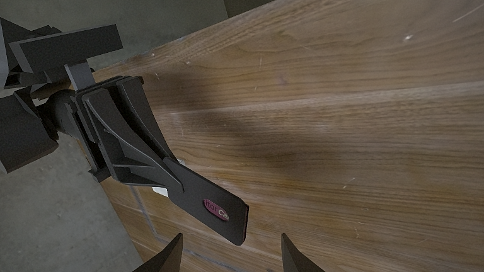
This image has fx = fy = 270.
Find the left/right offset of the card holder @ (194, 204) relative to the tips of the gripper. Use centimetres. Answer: 3.9cm to the left
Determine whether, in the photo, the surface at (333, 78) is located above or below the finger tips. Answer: above
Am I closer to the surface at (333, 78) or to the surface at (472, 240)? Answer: the surface at (333, 78)
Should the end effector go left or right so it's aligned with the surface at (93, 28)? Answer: left
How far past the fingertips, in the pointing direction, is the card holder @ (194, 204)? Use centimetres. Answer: about 6.4cm
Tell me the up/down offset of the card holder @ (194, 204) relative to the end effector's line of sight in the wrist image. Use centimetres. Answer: 0.6cm up
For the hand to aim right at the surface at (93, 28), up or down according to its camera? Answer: up
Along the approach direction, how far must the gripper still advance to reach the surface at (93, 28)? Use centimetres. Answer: about 7.8cm
